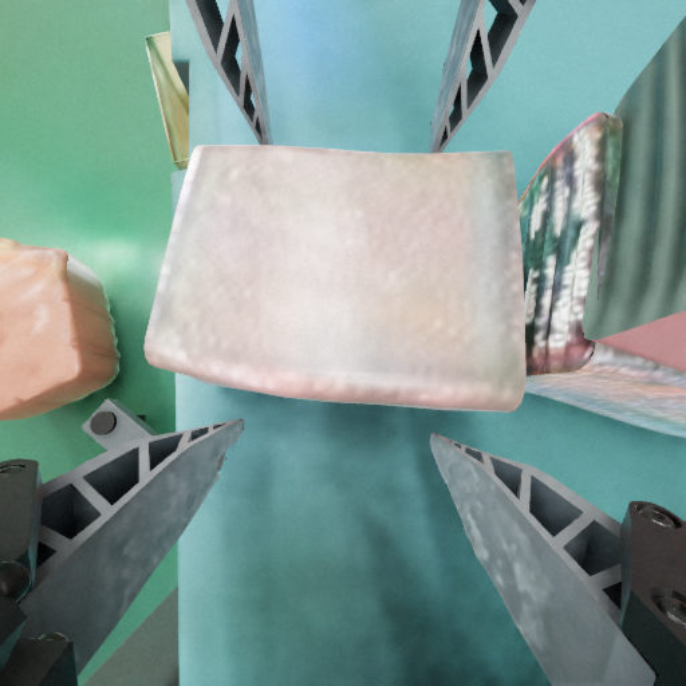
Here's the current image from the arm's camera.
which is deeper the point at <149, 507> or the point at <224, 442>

The point at <224, 442>

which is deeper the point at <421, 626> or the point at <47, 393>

The point at <47, 393>

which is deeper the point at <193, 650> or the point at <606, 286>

The point at <193, 650>

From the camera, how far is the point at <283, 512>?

Around 155 mm

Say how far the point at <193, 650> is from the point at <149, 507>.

Around 136 mm

